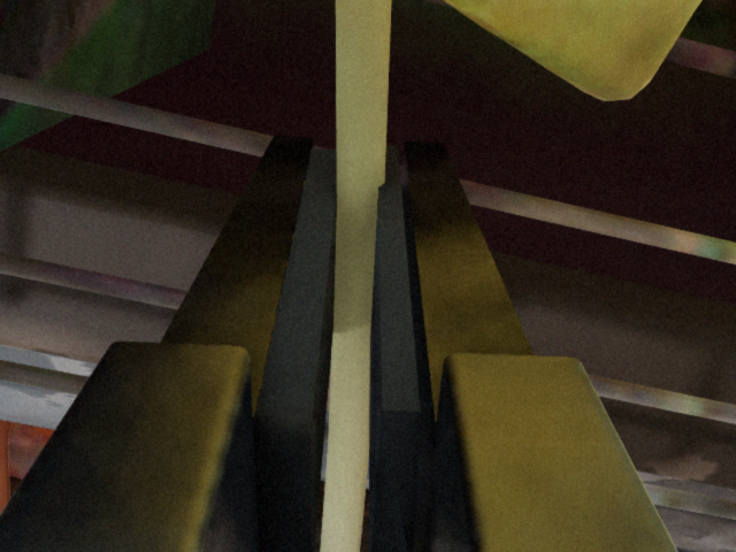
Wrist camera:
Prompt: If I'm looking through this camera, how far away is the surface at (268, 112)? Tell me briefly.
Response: I'd say 0.181 meters.

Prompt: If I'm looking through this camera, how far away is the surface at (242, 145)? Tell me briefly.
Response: I'd say 0.084 meters.

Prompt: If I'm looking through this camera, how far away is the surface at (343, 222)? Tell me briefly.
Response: I'd say 0.064 meters.

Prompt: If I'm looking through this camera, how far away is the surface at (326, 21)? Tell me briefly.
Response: I'd say 0.248 meters.

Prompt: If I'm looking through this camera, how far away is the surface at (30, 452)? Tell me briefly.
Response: I'd say 0.348 meters.

